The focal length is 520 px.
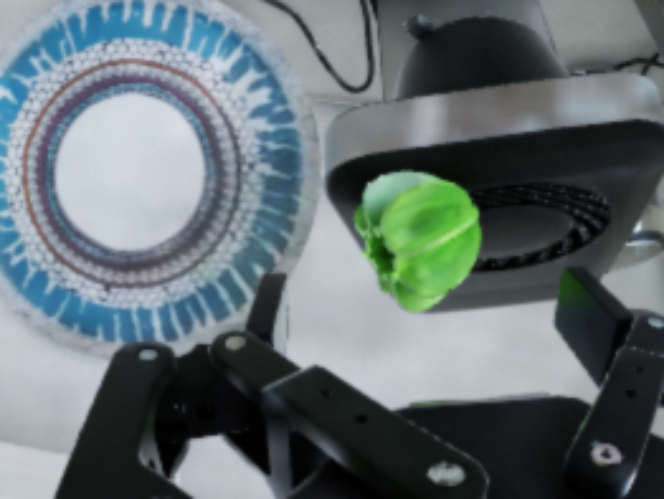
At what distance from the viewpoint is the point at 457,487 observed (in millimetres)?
67

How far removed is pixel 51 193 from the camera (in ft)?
1.732

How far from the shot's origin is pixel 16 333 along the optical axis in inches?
21.26

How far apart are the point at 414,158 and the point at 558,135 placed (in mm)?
63

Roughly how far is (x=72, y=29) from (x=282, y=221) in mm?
329

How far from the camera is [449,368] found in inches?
25.07

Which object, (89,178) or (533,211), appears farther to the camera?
(89,178)

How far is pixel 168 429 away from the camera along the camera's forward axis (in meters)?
0.107

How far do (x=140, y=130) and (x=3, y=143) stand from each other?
0.557 ft

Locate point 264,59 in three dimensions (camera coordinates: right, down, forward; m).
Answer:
(-0.073, -0.206, 0.540)

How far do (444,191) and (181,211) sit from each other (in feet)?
1.354

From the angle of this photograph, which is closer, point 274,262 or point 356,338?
point 274,262

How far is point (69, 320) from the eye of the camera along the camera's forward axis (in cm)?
55.2

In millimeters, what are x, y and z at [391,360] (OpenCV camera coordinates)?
(72, 136, 626)

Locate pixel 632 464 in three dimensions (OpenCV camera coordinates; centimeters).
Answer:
(4.5, 3.4, 6.7)

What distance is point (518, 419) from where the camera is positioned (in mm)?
89

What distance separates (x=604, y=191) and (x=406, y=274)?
0.113 meters

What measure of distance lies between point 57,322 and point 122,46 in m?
0.325

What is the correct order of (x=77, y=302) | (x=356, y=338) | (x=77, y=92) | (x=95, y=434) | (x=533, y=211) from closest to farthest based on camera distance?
(x=95, y=434)
(x=533, y=211)
(x=77, y=92)
(x=77, y=302)
(x=356, y=338)

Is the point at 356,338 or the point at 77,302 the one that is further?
the point at 356,338

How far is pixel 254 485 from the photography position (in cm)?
54.4

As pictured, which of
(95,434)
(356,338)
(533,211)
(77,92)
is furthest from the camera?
(356,338)

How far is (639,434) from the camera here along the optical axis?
7.2 centimetres
